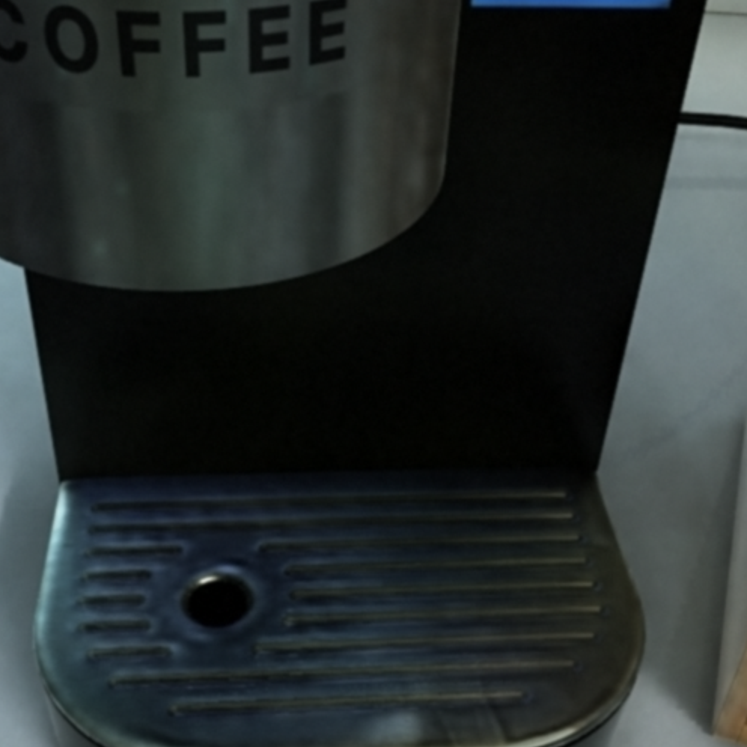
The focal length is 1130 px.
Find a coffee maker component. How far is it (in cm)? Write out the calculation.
Location: (133, 580)
Endpoints: (33, 627), (642, 612)
Size in the image = √((642 − 33)² + (627 − 612)²) = 609 px
True size ≈ 19.5 cm
Depth = focal length × true size ÷ size in the image = 1130 × 19.5 ÷ 609 = 36.2 cm
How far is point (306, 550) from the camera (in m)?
0.38
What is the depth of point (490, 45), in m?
0.32
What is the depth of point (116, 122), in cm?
19.8
